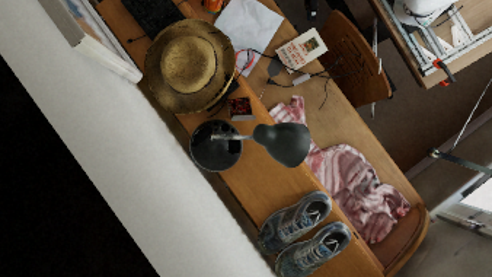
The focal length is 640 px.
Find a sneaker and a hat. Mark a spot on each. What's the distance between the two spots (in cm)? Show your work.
Sneaker: pixel (302, 257), depth ≈ 190.1 cm
Hat: pixel (175, 76), depth ≈ 189.7 cm
Offset in the image plane ≈ 65.9 cm
Depth offset = 190.1 - 189.7 = 0.4 cm
Straight-line distance = sqrt(offset in the image plane^2 + depth offset^2) = sqrt(65.9^2 + 0.4^2) = 65.9 cm
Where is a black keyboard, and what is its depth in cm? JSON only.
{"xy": [146, 22], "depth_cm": 200.4}
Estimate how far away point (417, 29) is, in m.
2.431
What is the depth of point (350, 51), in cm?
254.8
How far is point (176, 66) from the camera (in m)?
1.903
